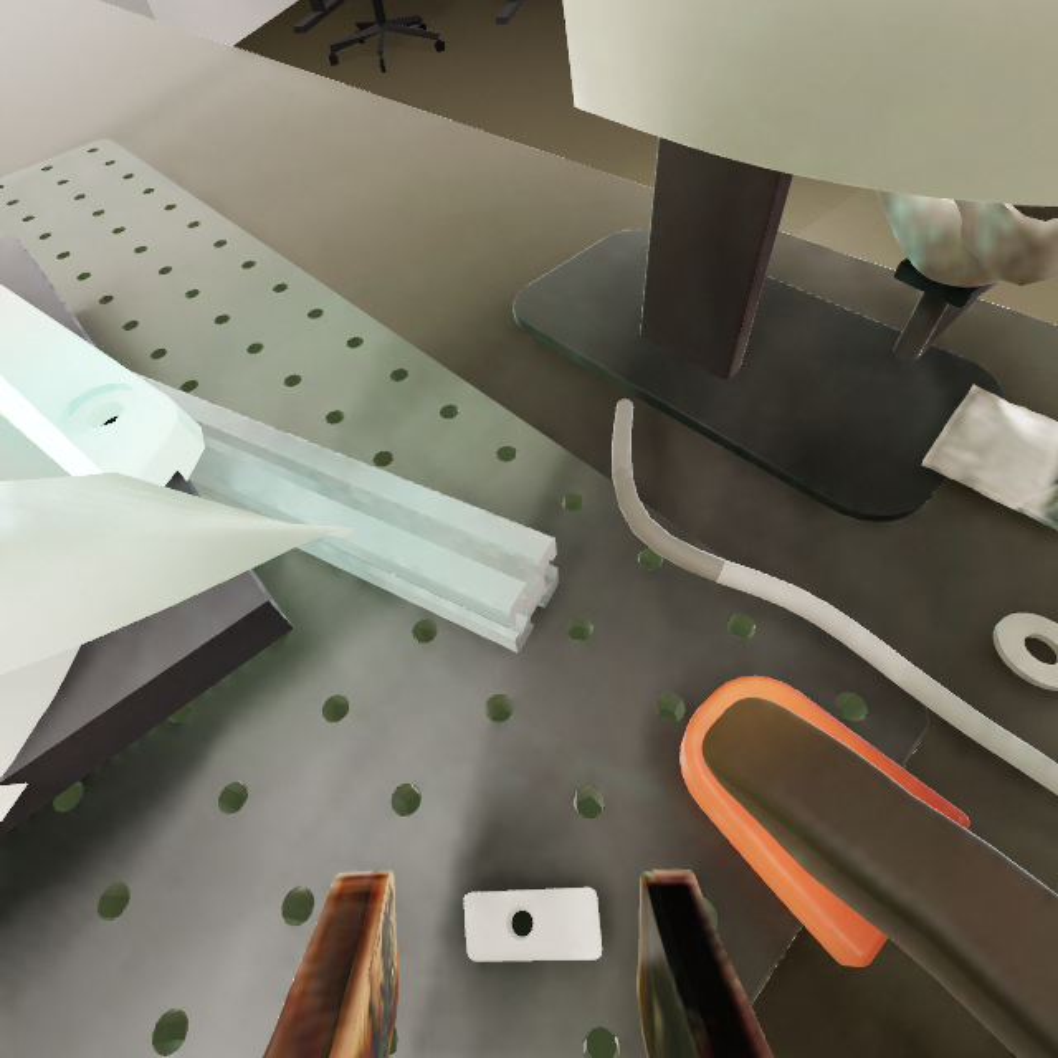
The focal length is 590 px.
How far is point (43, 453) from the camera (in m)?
0.102
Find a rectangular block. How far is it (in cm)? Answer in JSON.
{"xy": [569, 913], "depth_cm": 9.9}
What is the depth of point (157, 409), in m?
0.131
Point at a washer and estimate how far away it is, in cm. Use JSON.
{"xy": [1025, 625], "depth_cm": 13.6}
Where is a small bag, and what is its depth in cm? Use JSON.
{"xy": [964, 452], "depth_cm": 16.5}
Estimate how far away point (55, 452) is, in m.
0.105
